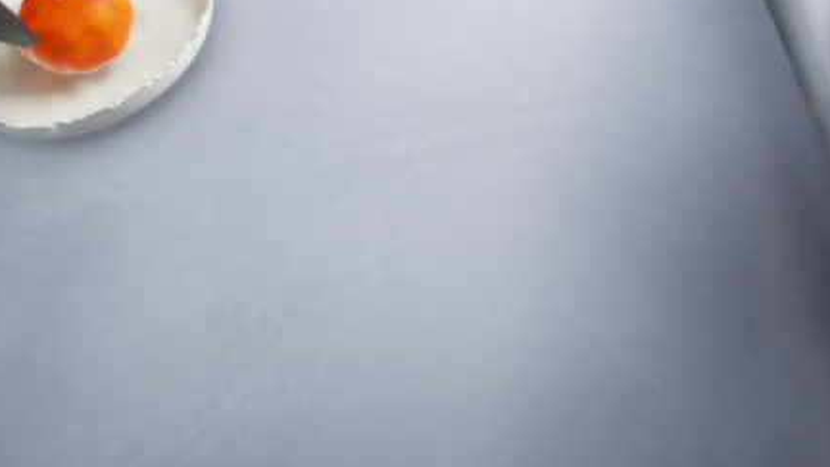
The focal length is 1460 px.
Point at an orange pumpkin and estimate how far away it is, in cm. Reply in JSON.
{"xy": [100, 22], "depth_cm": 95.6}
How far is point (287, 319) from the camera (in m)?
0.815
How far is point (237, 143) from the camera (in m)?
0.917
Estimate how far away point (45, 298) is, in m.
0.868
